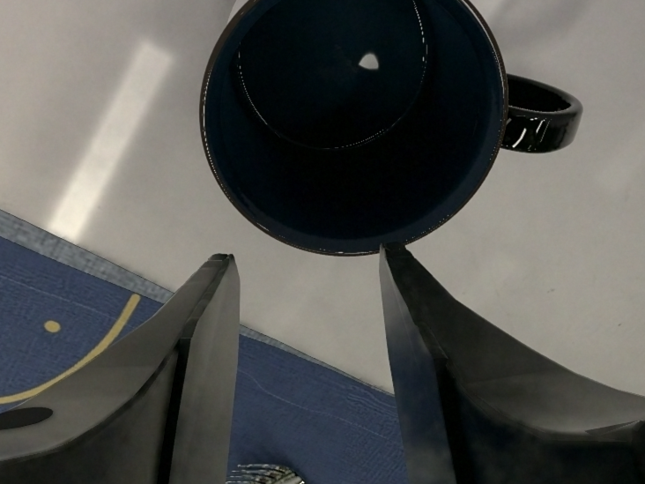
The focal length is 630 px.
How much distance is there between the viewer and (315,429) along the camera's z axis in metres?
0.361

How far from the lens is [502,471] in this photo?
62 mm

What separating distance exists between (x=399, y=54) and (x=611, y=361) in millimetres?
222

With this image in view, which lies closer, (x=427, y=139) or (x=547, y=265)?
(x=427, y=139)

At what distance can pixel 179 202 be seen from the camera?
0.933 feet

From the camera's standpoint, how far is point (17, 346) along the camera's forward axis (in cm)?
31.4

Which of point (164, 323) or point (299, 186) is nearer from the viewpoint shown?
point (164, 323)

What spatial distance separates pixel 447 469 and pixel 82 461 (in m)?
0.046

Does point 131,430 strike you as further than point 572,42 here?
No

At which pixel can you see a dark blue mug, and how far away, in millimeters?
(406,123), 267 millimeters

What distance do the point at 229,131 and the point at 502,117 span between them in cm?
8.8

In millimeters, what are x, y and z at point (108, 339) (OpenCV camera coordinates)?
(-105, 48, 317)

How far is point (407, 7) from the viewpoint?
247 mm

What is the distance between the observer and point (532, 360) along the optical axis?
3.28 inches

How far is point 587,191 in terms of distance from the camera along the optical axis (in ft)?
0.983

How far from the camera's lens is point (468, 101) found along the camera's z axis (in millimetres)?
212

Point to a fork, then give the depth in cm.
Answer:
(286, 480), 37.5 cm

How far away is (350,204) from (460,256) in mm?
100

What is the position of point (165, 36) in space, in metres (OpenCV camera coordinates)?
(-0.061, -0.080, 0.249)
